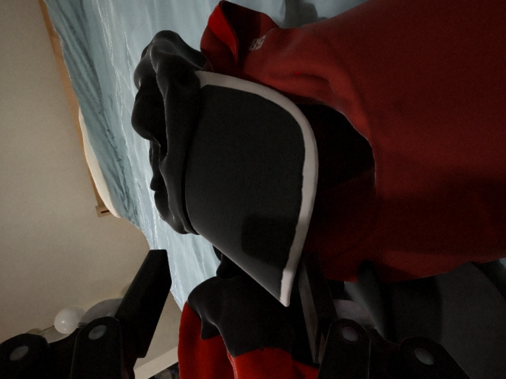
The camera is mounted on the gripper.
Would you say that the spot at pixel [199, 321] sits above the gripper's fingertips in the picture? No.
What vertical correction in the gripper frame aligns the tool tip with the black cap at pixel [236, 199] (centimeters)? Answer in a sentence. For the arm to point straight at the black cap at pixel [236, 199], its up/down shift in the end effector's frame is 2.4 cm up.
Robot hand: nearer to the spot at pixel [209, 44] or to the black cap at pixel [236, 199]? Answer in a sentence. The black cap at pixel [236, 199] — that one's closer.
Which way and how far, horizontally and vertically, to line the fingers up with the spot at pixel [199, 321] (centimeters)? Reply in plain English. 4.0 cm left and 13.1 cm down in the end effector's frame.
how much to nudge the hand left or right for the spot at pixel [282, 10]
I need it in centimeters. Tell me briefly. Close to 3.1 cm right.
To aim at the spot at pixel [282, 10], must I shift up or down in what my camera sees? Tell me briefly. Direction: up.
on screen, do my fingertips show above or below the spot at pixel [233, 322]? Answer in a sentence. In the 2D image, the fingertips are above the spot at pixel [233, 322].
